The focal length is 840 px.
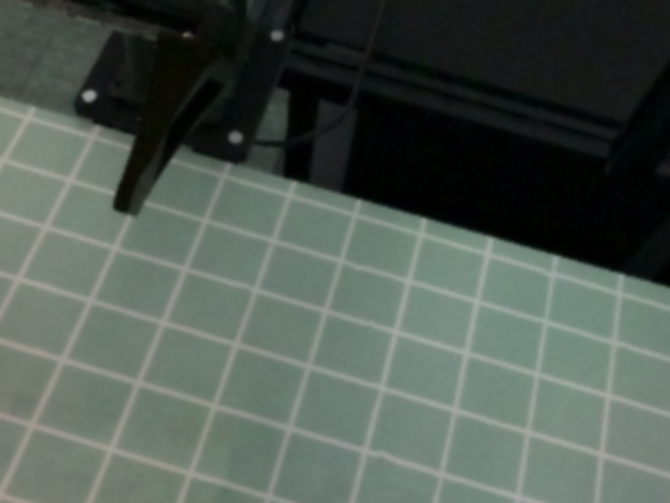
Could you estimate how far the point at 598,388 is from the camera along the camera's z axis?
0.537 meters

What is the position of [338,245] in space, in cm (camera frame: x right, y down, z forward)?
(0.3, -0.5, 56.3)

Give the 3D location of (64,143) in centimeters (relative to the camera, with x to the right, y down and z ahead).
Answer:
(-18.3, -7.4, 57.7)

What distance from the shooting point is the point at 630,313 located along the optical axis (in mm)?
560

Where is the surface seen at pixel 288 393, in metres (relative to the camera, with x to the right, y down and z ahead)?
(-0.027, 0.084, 0.519)

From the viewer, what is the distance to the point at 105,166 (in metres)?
0.572

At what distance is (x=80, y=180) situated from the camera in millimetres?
567

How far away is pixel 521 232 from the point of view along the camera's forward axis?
1.091m

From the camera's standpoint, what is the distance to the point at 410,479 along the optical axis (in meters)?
0.504

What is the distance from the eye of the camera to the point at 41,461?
492mm

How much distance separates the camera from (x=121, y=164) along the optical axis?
1.884 feet

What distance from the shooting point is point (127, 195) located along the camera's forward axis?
0.333 meters

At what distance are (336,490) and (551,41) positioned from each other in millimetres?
406

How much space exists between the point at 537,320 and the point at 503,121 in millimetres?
180
